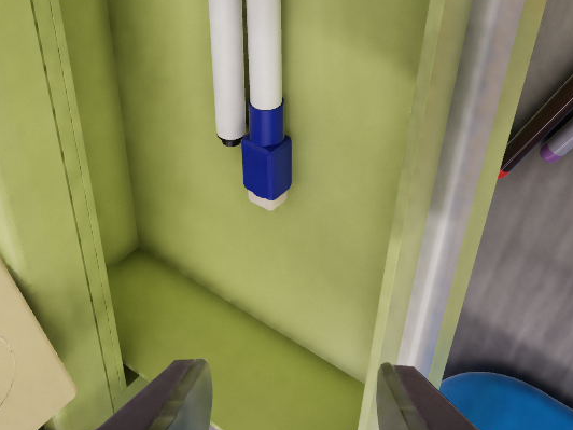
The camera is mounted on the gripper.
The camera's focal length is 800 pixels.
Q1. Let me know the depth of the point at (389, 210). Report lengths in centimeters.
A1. Depth: 25.3 centimeters.

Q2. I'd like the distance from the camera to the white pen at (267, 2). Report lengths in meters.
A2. 0.225 meters or so.

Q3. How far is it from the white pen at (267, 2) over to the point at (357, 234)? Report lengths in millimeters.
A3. About 84 millimeters, straight-line.

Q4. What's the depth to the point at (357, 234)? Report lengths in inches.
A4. I'd say 10.6 inches.

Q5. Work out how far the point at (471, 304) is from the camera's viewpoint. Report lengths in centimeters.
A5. The depth is 38.9 centimeters.

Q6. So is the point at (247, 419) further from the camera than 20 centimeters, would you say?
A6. yep

